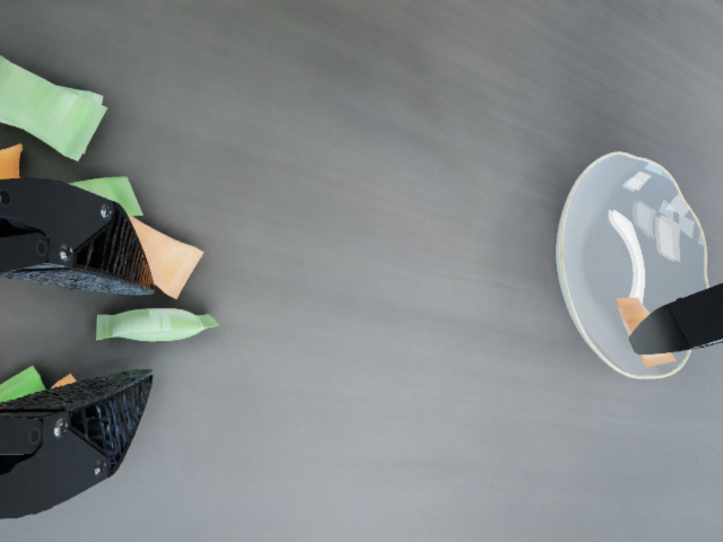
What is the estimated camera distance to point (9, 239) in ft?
0.333

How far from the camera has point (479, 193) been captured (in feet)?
0.972

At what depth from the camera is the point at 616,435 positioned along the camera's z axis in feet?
1.086

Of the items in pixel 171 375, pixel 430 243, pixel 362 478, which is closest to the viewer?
pixel 171 375

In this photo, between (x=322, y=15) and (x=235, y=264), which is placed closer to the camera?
(x=235, y=264)

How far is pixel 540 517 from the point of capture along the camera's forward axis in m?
0.291

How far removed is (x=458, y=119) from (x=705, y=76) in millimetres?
303

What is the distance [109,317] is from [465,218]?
20.7 cm

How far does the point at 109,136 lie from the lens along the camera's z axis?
0.652 feet

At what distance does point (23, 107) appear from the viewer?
167 mm

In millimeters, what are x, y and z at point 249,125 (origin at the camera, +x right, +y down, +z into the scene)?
(-58, -74, 230)

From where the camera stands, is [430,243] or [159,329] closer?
[159,329]

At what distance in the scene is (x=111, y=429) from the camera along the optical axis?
0.141m

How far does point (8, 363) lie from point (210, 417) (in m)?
0.084

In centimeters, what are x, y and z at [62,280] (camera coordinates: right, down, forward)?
(-9.7, 0.3, 14.2)

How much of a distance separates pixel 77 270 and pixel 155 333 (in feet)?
0.194

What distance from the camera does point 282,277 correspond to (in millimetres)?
230
